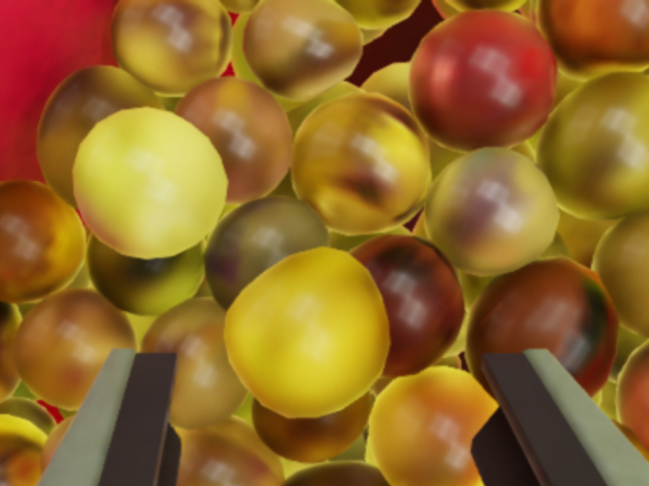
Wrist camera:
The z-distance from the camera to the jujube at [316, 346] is 6.8 in.
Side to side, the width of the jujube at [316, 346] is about 1.4 in.
